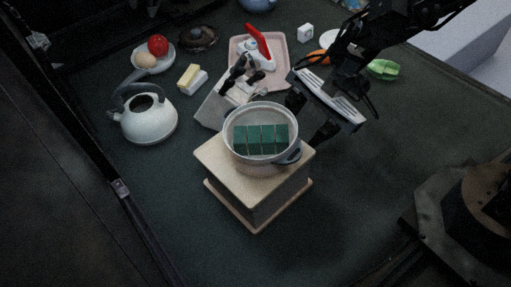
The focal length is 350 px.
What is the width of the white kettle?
Somewhere near 13.9 centimetres.
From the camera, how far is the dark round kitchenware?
Close to 93.5 centimetres.
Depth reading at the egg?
Looks like 85.8 centimetres.
